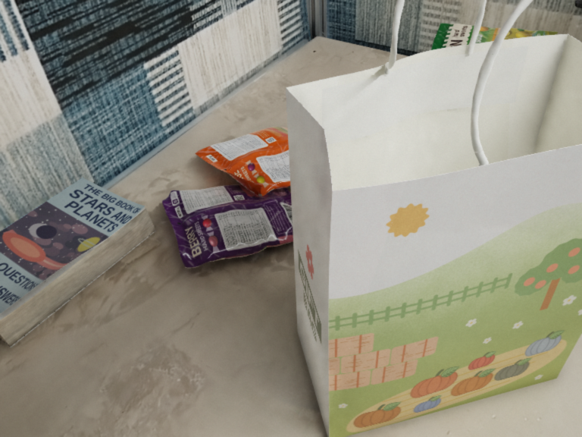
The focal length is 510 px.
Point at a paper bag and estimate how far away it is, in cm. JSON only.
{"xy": [489, 183], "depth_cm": 25.9}
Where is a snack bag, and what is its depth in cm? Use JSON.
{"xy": [258, 157], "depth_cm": 64.7}
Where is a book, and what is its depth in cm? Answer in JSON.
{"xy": [70, 233], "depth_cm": 57.2}
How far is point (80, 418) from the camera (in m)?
0.443
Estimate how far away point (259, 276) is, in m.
0.550
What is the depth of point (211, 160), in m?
0.660
